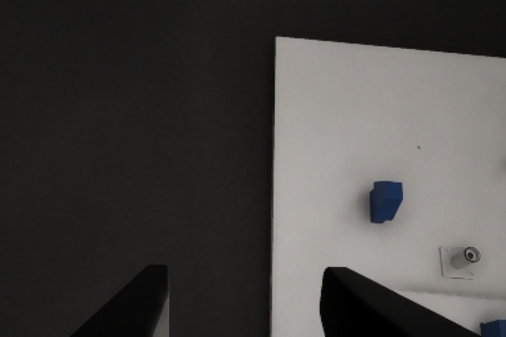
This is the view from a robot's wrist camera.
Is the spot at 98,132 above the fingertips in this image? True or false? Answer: true
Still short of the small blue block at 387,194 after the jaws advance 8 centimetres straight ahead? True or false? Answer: true
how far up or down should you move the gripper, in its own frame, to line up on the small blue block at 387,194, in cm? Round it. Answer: 5 centimetres down
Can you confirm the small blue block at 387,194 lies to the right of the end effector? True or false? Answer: true
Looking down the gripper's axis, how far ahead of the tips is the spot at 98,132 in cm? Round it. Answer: 24 centimetres
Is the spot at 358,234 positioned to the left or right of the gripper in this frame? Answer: right
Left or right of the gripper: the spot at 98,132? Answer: left
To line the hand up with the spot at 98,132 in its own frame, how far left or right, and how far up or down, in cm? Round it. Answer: 6 centimetres left; 3 centimetres down
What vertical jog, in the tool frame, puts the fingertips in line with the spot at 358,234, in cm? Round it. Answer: 8 centimetres down
